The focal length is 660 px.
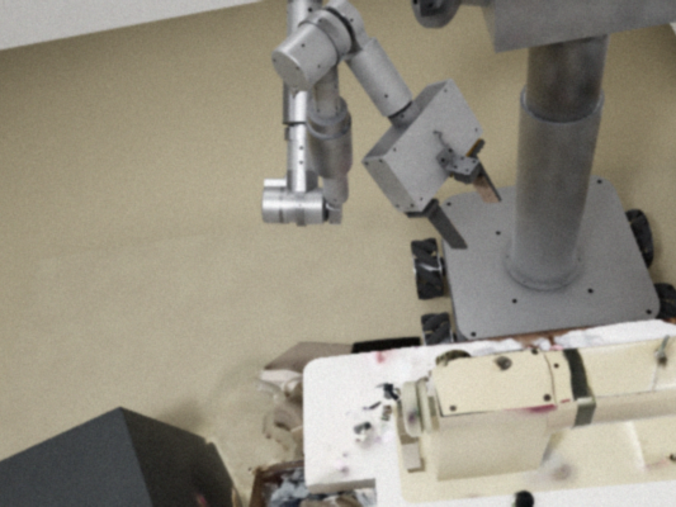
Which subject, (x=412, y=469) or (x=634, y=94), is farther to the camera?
(x=634, y=94)

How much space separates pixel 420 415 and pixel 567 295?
0.910 m

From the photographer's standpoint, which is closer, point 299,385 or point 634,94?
point 299,385

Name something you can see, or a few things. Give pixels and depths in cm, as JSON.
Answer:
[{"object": "beige sewing machine hand wheel", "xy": [412, 413], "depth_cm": 85.6}]

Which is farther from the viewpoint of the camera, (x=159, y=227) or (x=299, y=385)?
(x=159, y=227)

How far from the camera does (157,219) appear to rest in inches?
96.96

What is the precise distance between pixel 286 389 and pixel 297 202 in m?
1.006

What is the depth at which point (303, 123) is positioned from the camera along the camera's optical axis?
1008 millimetres

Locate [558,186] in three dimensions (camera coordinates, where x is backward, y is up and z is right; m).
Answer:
(-1.359, 0.138, 0.458)

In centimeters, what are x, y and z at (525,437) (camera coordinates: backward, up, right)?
(-87.2, -24.5, 25.0)

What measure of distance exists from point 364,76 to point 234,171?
6.095 feet

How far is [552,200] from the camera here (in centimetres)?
139.6

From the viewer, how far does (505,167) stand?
90.80 inches

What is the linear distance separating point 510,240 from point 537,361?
95.7 cm

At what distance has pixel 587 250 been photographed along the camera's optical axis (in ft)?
5.578

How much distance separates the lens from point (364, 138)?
99.11 inches

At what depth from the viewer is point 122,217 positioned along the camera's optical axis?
2504 millimetres

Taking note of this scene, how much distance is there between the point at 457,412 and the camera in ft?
2.709
